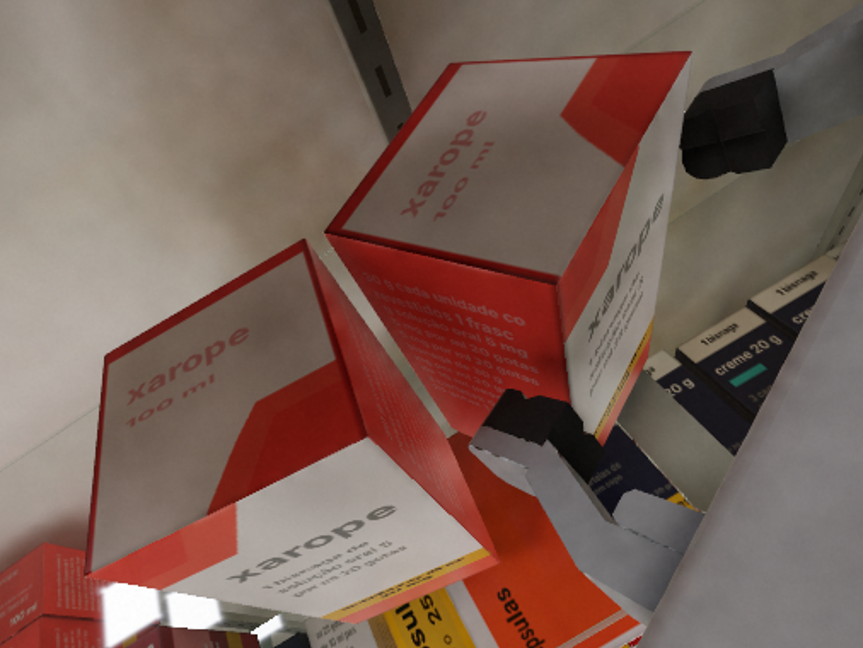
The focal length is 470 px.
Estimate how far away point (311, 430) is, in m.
0.082
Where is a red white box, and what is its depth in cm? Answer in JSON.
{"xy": [572, 214], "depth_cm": 8.5}
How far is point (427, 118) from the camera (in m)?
0.116
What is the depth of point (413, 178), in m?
0.107
